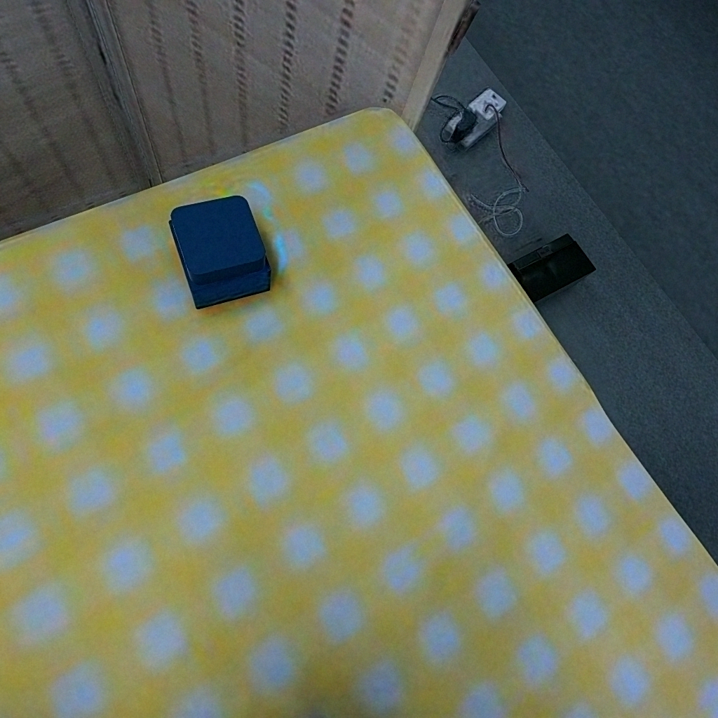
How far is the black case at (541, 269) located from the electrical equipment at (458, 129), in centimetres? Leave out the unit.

51.4

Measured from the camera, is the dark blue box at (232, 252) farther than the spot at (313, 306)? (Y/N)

N

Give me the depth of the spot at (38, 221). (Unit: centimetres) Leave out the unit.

89.3

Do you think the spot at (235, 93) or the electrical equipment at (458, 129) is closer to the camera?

spot at (235, 93)

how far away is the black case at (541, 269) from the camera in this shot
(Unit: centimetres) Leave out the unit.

127.9

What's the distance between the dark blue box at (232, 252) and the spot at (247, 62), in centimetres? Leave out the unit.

41.8

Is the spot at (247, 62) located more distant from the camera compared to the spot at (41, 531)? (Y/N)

Y

